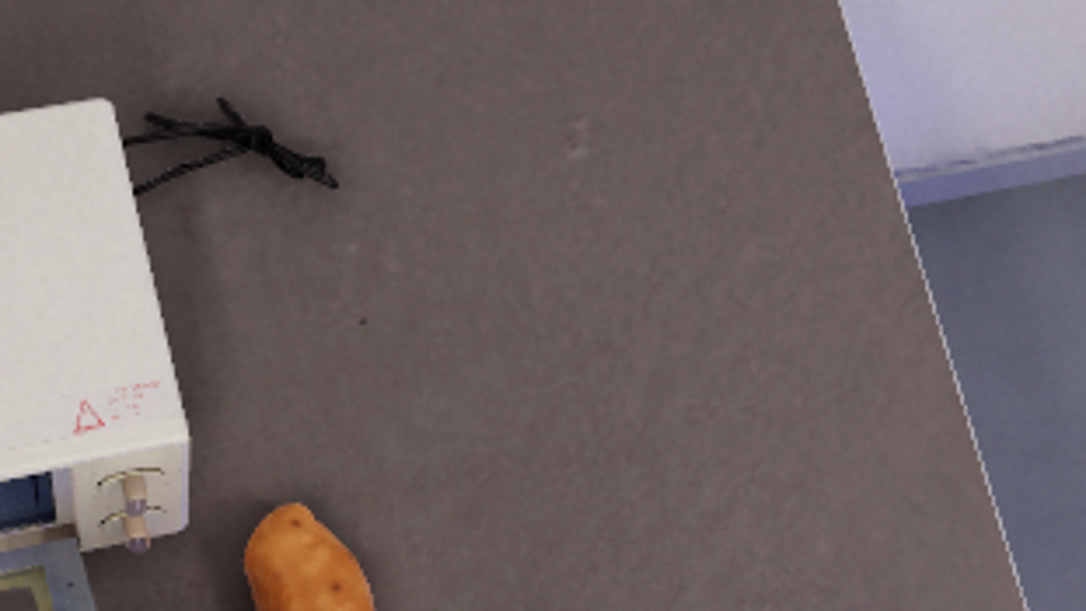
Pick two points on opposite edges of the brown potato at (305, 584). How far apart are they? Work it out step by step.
True size ~ 6.4 cm
Edges: (258, 609), (355, 560)
Size in pixels = sqrt((355 - 258)**2 + (609 - 560)**2) = 109 px
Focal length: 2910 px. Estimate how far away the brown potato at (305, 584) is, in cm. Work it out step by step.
Depth = focal length * true size / size in pixels = 2910 * 6.4 / 109 = 170.9 cm
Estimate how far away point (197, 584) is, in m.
1.761
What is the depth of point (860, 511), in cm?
186.3
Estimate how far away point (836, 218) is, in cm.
192.2
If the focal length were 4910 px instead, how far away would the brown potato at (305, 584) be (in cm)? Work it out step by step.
Depth = focal length * true size / size in pixels = 4910 * 6.4 / 109 = 288.3 cm
